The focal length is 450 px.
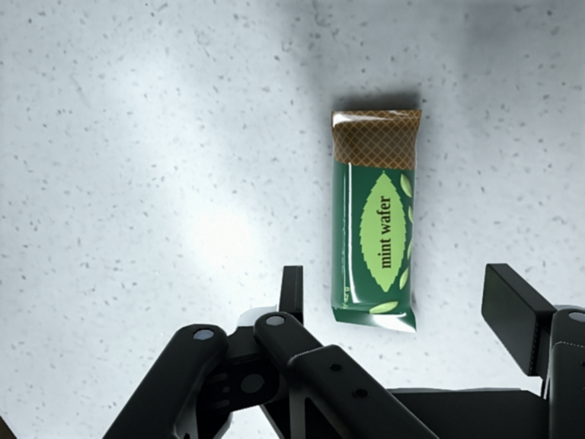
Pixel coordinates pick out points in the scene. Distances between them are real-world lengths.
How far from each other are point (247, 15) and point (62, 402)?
268 millimetres

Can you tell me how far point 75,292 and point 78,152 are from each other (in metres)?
0.09

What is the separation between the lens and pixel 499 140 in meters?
0.24

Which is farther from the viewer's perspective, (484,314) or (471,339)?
(471,339)

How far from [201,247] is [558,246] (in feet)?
0.67

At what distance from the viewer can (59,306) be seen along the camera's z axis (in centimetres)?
27.6

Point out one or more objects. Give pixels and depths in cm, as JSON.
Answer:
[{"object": "green snack pack", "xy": [372, 285], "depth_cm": 24.3}]

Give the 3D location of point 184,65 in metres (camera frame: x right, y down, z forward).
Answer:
(-0.055, -0.079, 0.231)

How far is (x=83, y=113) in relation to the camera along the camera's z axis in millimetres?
240

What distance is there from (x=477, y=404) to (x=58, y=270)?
0.824 ft

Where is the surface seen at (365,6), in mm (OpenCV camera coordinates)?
(36, -104, 220)

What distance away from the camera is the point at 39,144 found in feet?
0.81

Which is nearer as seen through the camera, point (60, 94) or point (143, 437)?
point (143, 437)

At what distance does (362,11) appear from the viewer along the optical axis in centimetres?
22.1

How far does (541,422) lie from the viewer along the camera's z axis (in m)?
0.09

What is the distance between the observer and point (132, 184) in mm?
251

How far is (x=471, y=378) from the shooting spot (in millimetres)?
282

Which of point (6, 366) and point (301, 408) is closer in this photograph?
point (301, 408)
